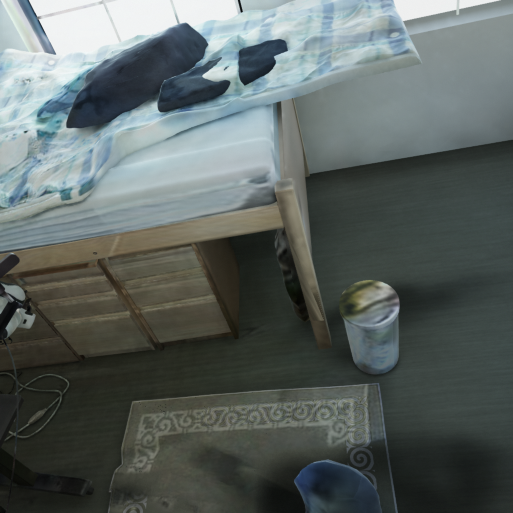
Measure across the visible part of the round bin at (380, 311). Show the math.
Actual size ~ 21.4 cm
Opposite edges: (345, 327), (398, 327)
Size in the image = 398 - 345 = 53 px
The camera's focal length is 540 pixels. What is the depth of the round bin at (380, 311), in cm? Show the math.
Distance from the camera = focal length * actual size / size in the image = 540 * 21.4 / 53 = 218.0 cm
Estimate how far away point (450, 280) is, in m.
2.670
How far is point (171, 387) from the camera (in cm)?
261.4
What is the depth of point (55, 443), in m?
2.545
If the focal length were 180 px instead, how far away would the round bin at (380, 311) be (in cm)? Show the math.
Distance from the camera = focal length * actual size / size in the image = 180 * 21.4 / 53 = 72.7 cm
